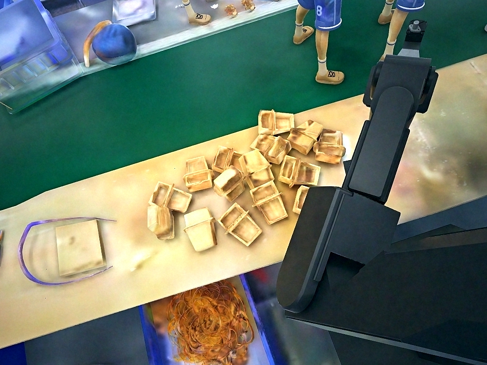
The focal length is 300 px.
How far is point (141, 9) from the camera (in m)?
1.044
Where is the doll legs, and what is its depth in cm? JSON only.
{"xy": [402, 13], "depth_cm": 70.5}
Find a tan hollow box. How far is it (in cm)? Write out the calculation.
Pixel: (281, 122)
Endpoints: (258, 122), (293, 122)
Apparent span = 293 - 258 = 35 px
Physical span ≈ 8.8 cm
Depth = focal length × physical span / apparent span = 300 × 8.8 / 35 = 75.4 cm
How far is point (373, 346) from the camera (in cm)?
95.8
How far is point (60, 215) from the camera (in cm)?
75.3
